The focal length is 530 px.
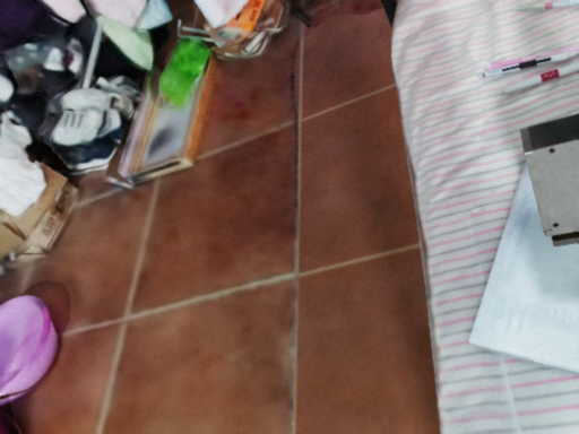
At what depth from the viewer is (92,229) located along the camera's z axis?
203.9 centimetres

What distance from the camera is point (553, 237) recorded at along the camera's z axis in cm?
45.0

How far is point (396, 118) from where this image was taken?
1572 millimetres

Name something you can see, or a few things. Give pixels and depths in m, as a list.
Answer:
- pale pen (535, 7): 0.880 m
- long rectangular box (173, 137): 2.108 m
- white pen (544, 60): 0.807 m
- green plastic bag (179, 87): 2.158 m

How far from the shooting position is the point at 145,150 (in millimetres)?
2127

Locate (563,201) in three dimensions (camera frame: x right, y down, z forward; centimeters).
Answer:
(21.8, -1.2, 42.1)

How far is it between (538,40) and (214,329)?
3.435ft

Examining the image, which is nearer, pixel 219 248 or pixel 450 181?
pixel 450 181

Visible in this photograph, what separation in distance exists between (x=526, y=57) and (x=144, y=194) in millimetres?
1497

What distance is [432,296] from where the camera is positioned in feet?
2.27

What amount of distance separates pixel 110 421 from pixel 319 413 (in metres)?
0.64

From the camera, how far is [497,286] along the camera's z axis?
0.65m

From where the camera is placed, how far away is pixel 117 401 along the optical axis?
4.878ft

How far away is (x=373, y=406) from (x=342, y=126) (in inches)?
34.60

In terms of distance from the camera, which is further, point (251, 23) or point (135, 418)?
point (251, 23)

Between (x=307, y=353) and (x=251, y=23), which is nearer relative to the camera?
(x=307, y=353)

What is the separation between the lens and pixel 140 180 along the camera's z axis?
205.7cm

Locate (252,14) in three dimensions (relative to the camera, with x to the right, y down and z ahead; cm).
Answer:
(-13.8, -76.0, 198.2)
